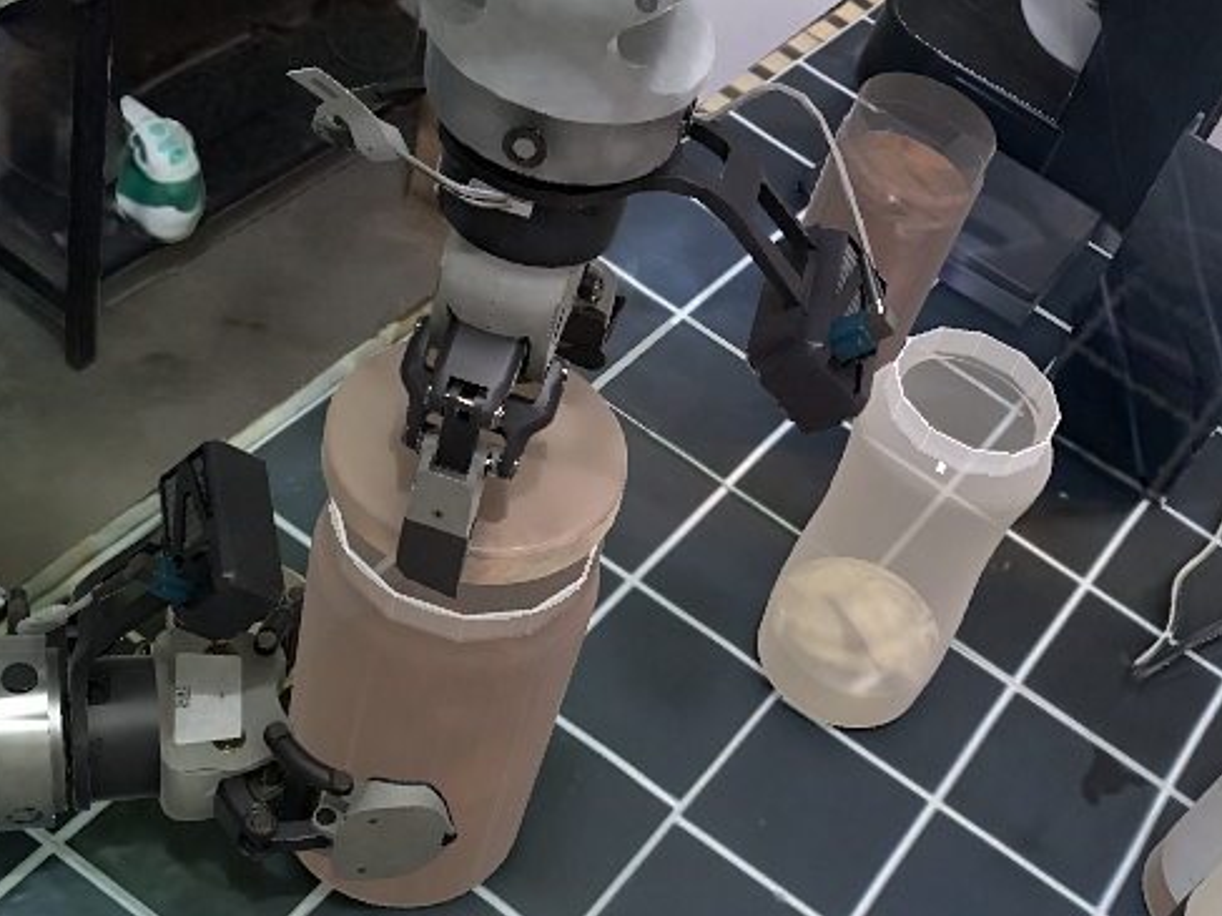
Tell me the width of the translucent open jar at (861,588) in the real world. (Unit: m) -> 0.082 m
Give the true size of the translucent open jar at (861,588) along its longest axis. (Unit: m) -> 0.214 m
